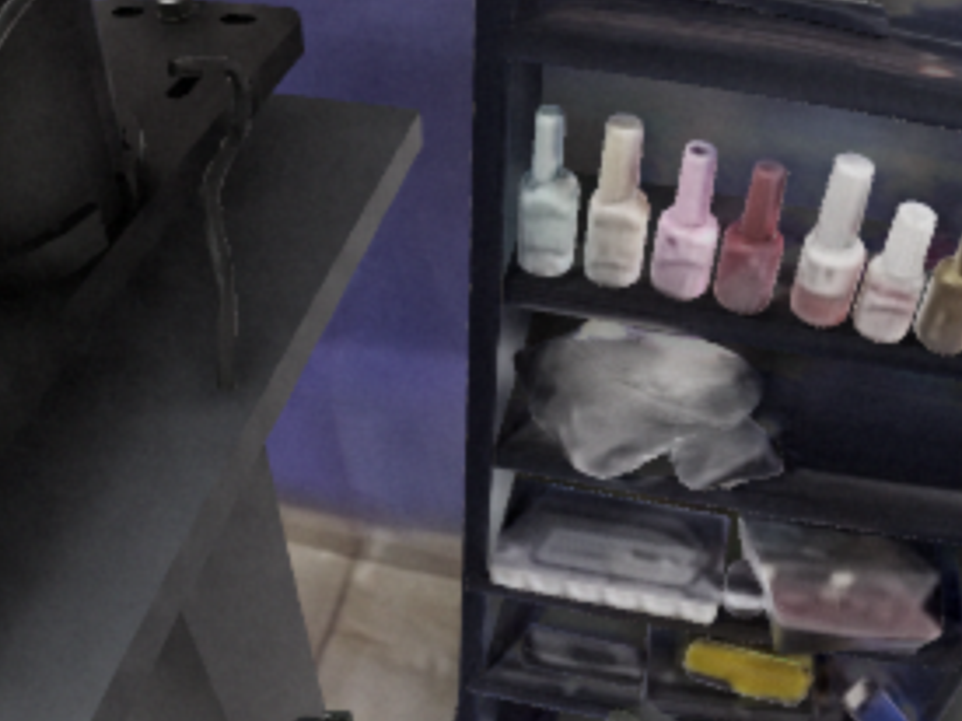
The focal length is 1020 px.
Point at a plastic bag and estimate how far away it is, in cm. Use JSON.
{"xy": [585, 383], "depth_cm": 50.3}
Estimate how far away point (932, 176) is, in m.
0.463
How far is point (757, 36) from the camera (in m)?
0.383
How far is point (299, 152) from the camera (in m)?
0.267
